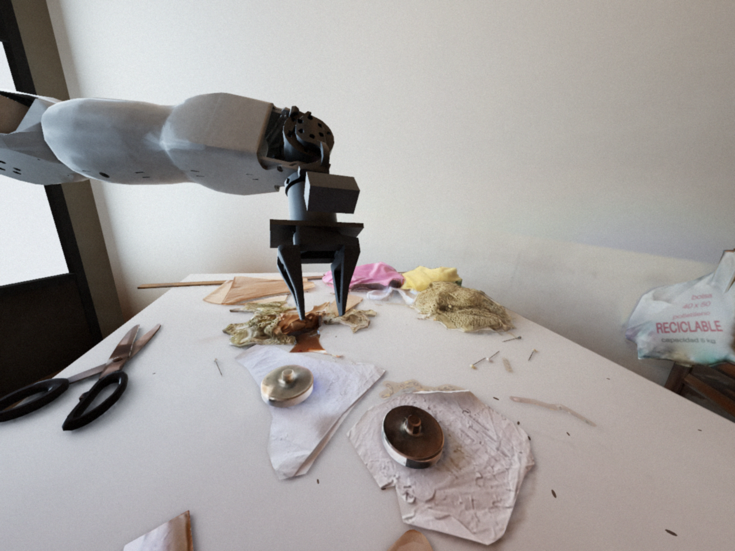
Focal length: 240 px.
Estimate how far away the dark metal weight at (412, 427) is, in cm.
25.5
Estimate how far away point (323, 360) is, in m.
0.400
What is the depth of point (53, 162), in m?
0.320
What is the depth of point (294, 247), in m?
0.241
